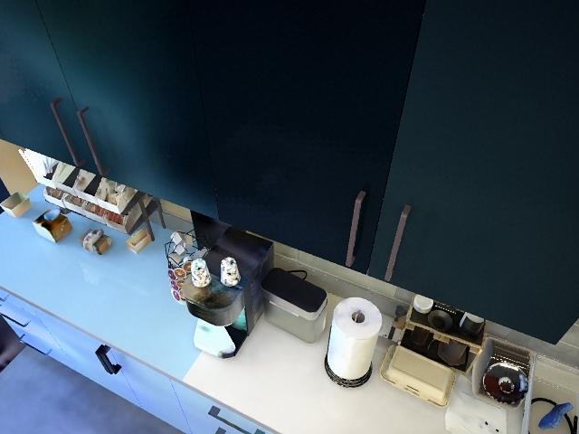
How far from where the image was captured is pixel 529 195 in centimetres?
82.9

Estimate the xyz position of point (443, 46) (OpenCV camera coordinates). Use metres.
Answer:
(0.245, -0.271, 0.724)

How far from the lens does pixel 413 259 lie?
3.498 ft

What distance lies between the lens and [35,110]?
4.491ft

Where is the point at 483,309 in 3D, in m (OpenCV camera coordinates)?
(0.455, 0.218, 1.072)

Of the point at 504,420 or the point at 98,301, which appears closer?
the point at 504,420

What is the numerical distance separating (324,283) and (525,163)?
3.737 feet

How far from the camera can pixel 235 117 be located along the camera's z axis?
1.02 m

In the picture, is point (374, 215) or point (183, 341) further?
point (183, 341)

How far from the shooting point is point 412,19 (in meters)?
0.72

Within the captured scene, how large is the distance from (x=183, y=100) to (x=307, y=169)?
338mm

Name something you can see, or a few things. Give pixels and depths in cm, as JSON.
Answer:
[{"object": "paper towel roll", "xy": [352, 352], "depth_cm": 142.1}, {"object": "black coffee machine", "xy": [237, 300], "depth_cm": 146.6}, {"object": "metal paper towel holder", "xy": [362, 380], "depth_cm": 158.1}, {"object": "beige takeout box", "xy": [425, 380], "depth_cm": 153.0}, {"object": "container", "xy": [517, 356], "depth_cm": 146.2}]

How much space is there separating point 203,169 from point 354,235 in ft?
1.45

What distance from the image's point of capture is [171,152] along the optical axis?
47.48 inches

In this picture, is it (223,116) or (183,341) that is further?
(183,341)

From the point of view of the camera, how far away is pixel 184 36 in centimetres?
93.5

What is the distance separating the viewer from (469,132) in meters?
0.80

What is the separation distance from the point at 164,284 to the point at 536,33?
5.277 ft
